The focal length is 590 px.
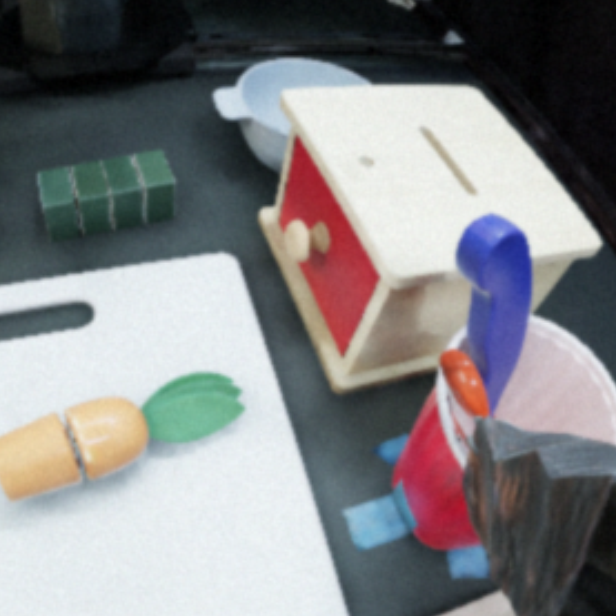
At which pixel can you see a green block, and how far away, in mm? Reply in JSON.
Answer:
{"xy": [94, 199], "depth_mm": 354}

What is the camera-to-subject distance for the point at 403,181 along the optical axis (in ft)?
0.99

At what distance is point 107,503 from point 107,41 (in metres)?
0.41

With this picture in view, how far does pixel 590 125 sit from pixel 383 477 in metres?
0.41

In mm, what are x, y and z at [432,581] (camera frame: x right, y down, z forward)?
(72, 144, 288)

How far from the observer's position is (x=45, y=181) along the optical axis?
0.35 meters

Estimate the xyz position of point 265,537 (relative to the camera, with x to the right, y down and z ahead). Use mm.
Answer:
(-19, 115, 278)

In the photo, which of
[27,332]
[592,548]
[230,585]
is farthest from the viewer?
[27,332]

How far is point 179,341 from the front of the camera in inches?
13.21

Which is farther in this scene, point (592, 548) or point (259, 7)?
point (259, 7)

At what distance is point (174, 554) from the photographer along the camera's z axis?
0.861ft

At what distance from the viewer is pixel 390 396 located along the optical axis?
351 millimetres

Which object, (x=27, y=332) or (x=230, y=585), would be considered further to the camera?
(x=27, y=332)

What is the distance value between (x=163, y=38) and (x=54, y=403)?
37.1 centimetres

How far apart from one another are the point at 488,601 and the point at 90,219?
33.6cm

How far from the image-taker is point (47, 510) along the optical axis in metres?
0.26

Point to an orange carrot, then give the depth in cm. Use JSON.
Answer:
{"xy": [110, 425], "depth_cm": 25.8}

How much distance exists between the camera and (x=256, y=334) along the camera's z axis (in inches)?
13.75

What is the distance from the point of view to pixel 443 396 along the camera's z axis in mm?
224
